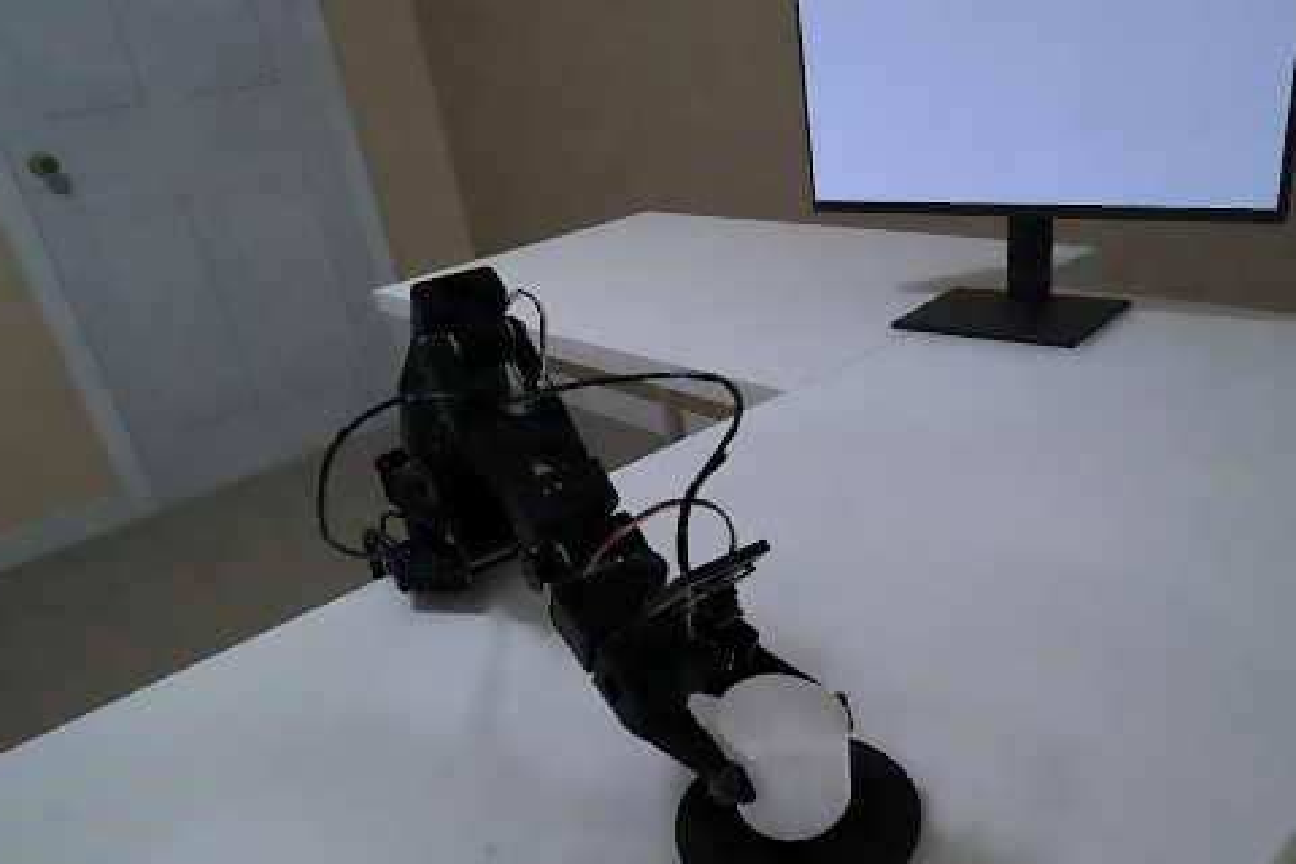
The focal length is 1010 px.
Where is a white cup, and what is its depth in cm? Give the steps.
Location: (789, 735)
Opposite edges: (779, 675), (787, 839)
Apparent span = sqrt((787 - 779)**2 + (839 - 675)**2) = 164 px
True span ~ 7.7 cm
Depth = focal length * true span / apparent span = 1010 * 7.7 / 164 = 47.4 cm
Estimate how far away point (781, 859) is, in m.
0.47
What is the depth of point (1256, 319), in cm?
103.3
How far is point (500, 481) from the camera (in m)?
0.54
